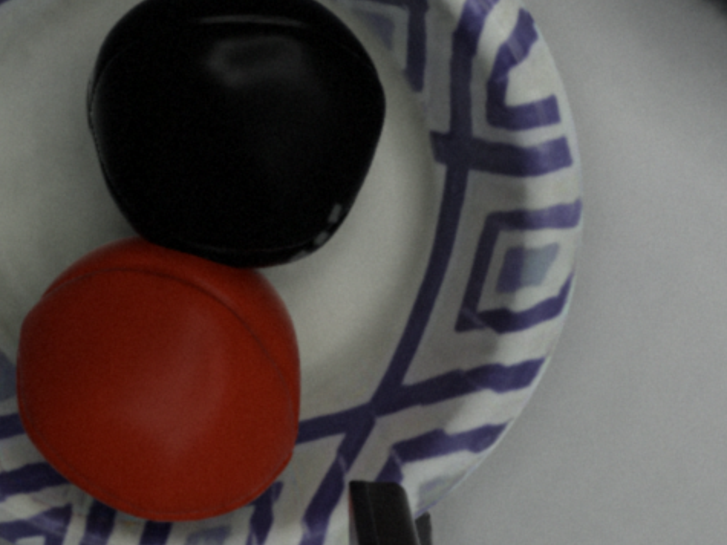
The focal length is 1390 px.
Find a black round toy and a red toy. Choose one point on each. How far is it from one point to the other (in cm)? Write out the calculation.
Black round toy: pixel (237, 130), depth ≈ 24.6 cm
Red toy: pixel (130, 366), depth ≈ 25.2 cm
Gap across the image ≈ 4.6 cm
Depth gap = 25.2 - 24.6 = 0.6 cm
Total distance = √(gap across the image² + depth gap²) = √(4.6² + 0.6²) = 4.6 cm
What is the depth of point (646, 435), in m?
0.316
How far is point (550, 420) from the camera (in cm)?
31.5
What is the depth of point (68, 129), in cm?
29.8
